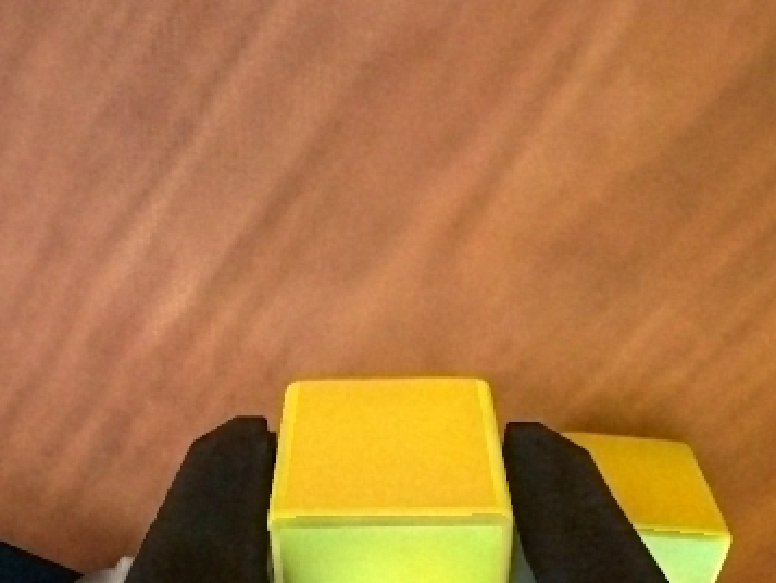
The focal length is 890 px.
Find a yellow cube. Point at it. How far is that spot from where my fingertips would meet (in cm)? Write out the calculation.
Where the fingertips would meet: pixel (388, 490), depth ≈ 13.1 cm
Yellow cube: pixel (416, 516), depth ≈ 10.5 cm
Ahead = object depth - fingertip depth = 10.5 - 13.1 = -2.6 cm
Right of the fingertips ≈ 0.3 cm
Down from the fingertips ≈ -0.2 cm
Total distance = √(ahead² + right² + down²) = √((-2.6)² + 0.3² + (-0.2)²) = 2.6 cm
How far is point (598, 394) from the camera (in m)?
0.185
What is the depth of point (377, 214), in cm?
16.4
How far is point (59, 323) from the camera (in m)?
0.177
